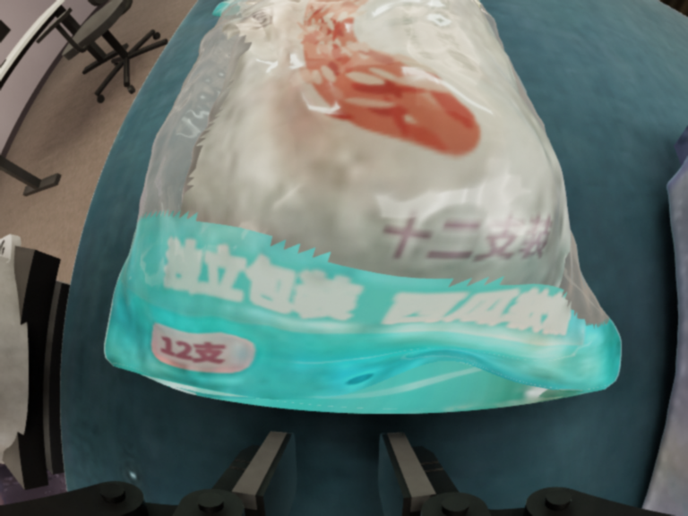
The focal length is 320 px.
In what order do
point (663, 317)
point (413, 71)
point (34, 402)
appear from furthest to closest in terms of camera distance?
point (34, 402) > point (663, 317) > point (413, 71)

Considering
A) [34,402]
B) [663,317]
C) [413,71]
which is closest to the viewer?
[413,71]

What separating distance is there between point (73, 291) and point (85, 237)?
0.112 ft

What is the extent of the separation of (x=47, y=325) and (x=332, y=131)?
222 millimetres

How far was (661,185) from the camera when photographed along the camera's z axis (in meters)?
0.099

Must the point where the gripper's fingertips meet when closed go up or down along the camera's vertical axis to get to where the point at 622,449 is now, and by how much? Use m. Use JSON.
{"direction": "down", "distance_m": 0.017}

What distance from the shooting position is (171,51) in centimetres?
18.8

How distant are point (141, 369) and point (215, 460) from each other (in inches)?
2.01

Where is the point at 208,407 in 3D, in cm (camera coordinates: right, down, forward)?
(-5.5, 6.0, 10.9)

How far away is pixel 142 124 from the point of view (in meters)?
0.165

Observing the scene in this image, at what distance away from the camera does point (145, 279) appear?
0.078 meters

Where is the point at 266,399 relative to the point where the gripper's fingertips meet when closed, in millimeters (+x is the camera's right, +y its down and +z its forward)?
(-19, -23, 1)

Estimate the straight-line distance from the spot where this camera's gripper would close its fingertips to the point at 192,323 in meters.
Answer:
0.058

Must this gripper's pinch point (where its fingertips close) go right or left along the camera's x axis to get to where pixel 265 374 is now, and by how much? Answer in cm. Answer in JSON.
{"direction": "left", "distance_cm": 1.9}

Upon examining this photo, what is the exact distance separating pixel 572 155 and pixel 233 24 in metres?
0.149

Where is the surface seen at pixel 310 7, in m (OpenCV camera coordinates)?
(-0.011, -0.083, 0.081)

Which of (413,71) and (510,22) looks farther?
(510,22)

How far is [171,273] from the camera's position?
0.249ft

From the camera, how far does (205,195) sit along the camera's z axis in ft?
0.243

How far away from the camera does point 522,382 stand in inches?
2.53

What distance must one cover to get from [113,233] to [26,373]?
11.1 cm

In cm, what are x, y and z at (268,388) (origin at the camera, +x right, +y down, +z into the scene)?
(-2.0, 3.5, 7.7)

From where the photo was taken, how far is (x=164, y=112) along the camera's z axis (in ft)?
0.536

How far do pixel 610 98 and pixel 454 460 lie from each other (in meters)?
0.197

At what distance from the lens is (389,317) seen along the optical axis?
0.067 m

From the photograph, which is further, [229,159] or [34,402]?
[34,402]

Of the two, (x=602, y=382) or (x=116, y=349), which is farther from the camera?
(x=116, y=349)
